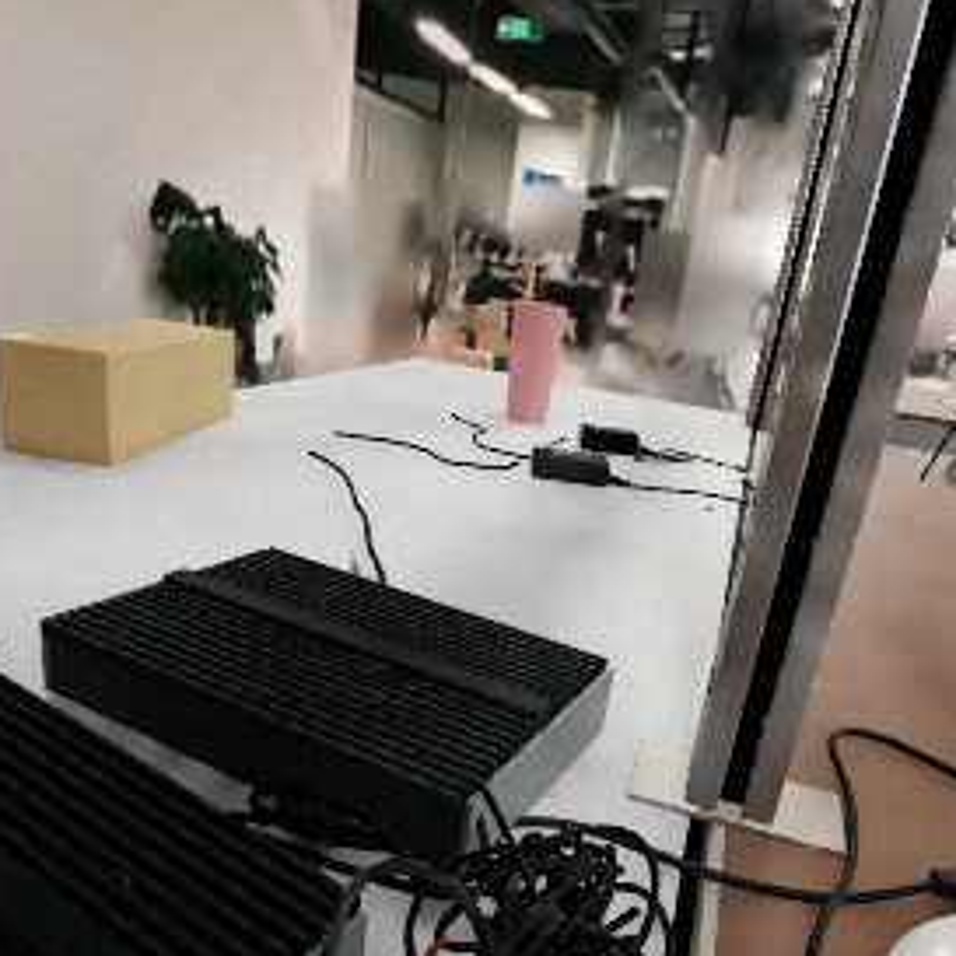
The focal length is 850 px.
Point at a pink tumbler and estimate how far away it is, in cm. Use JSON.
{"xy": [537, 334], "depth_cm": 118.7}
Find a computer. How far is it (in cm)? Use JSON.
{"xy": [453, 716], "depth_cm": 35.5}
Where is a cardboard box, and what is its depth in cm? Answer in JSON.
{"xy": [152, 393], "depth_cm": 80.9}
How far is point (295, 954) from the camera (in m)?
0.236
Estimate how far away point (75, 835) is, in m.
0.259
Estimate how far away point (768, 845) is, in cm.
37.3
